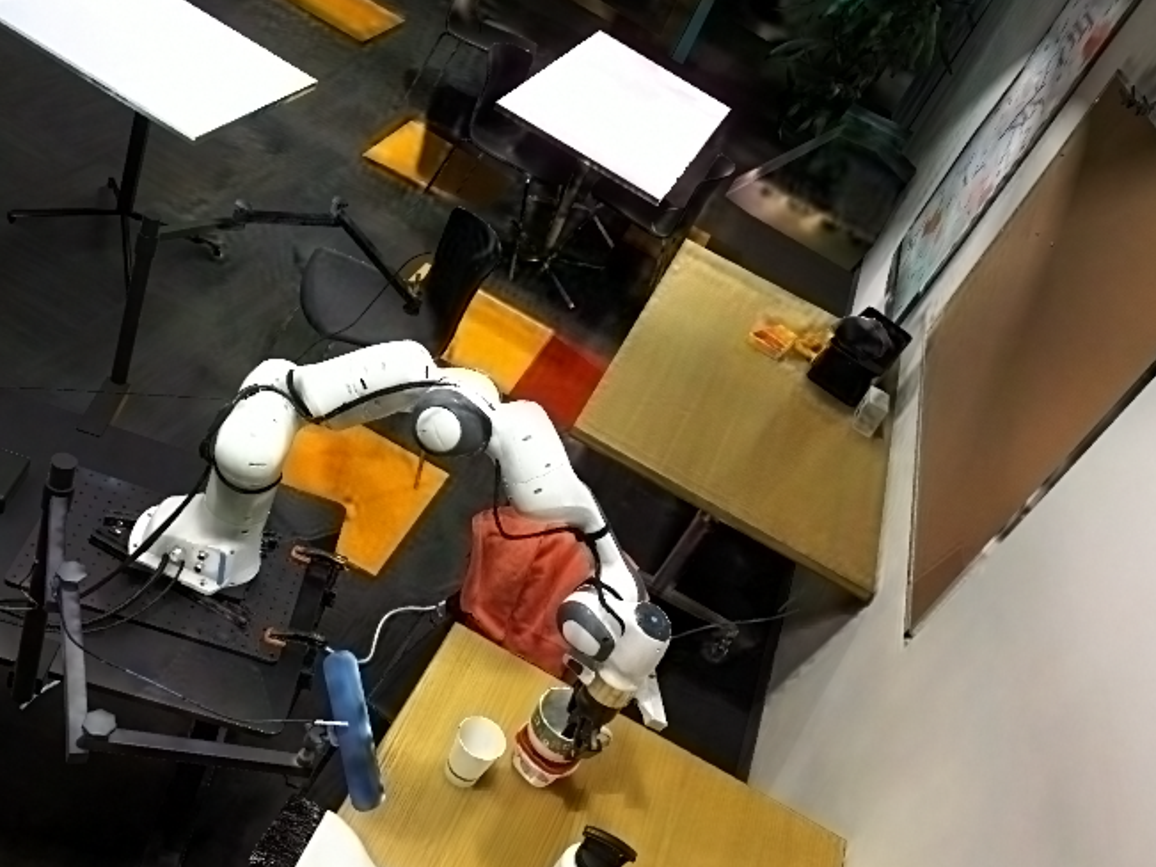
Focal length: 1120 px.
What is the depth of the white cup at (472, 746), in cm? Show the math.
True size ≈ 12.3 cm
Endpoints: (445, 774), (495, 724)
Size in the image = √((495 − 445)² + (774 − 724)²) = 71 px
Distance = focal length × true size / size in the image = 1120 × 12.3 / 71 = 194.0 cm
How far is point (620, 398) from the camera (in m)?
3.152
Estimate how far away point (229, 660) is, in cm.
191.0
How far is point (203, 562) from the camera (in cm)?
192.1
